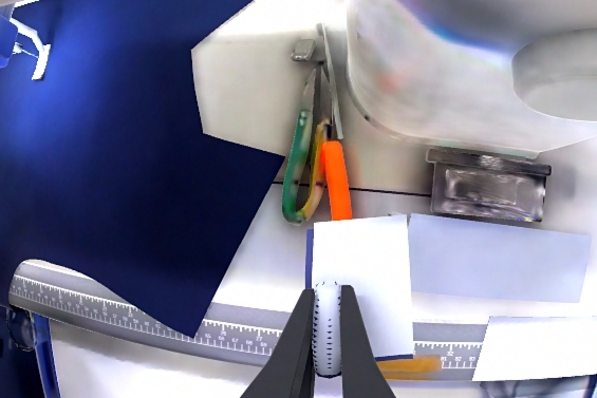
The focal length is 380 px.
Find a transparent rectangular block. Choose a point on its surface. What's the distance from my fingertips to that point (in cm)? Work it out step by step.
Where the fingertips would meet: pixel (328, 297), depth ≈ 11.9 cm
Transparent rectangular block: pixel (469, 182), depth ≈ 21.9 cm
Forward = object depth − fingertip depth = 21.9 − 11.9 = 10.0 cm
Right of the fingertips ≈ 7.8 cm
Down from the fingertips ≈ -4.5 cm
Distance = √(forward² + right² + down²) = √(10.0² + 7.8² + (-4.5)²) = 13.5 cm
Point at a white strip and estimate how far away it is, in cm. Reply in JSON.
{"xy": [554, 339], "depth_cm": 22.9}
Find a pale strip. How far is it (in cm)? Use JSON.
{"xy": [490, 272], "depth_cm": 22.9}
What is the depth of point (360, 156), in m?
0.231
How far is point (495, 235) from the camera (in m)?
0.228
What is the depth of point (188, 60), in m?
0.230
